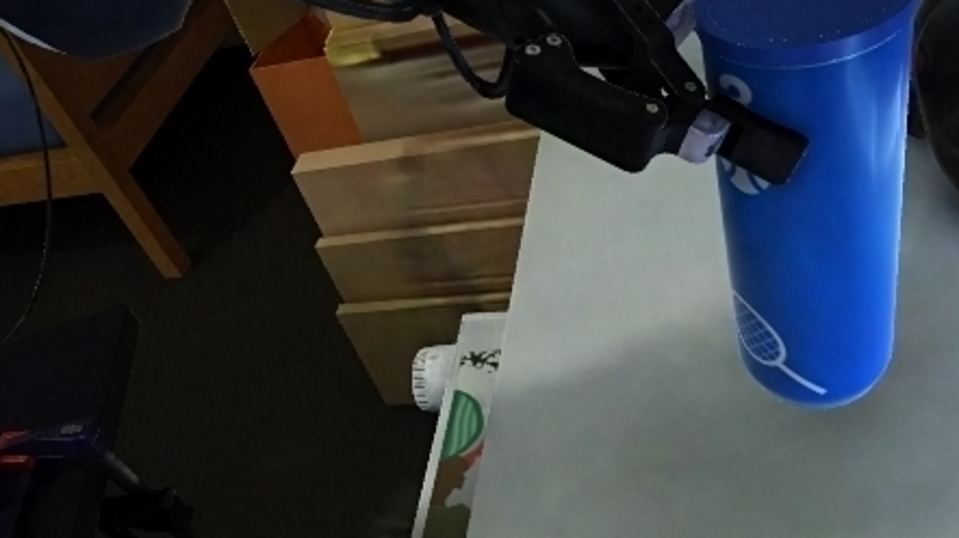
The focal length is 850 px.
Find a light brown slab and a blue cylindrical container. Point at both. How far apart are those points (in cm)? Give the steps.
Light brown slab: pixel (359, 194), depth: about 132.1 cm
Blue cylindrical container: pixel (799, 332), depth: about 36.5 cm
Offset across the image: about 32.9 cm
Depth offset = 132.1 - 36.5 = 95.6 cm
Distance = sqrt(offset across the image^2 + depth offset^2) = sqrt(32.9^2 + 95.6^2) = 101.1 cm
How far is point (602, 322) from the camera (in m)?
0.539
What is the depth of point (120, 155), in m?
1.962
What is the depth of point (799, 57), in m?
0.274
